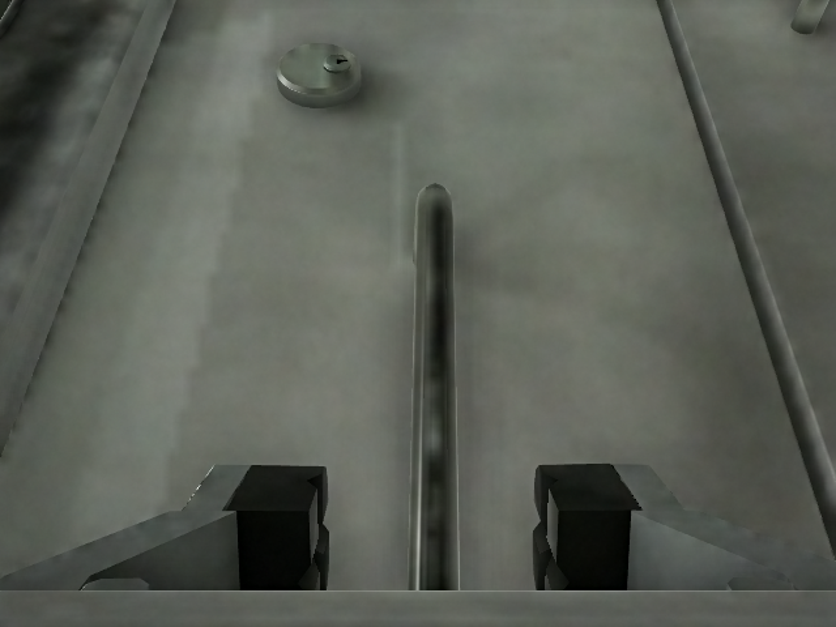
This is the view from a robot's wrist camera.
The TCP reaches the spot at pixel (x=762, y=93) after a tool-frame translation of 0.101 m to the right, 0.069 m up and 0.138 m forward.
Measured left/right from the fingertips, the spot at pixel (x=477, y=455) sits 0.010 m to the right.
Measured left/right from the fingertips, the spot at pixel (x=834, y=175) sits 0.111 m to the right.
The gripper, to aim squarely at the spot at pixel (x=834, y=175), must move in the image up.
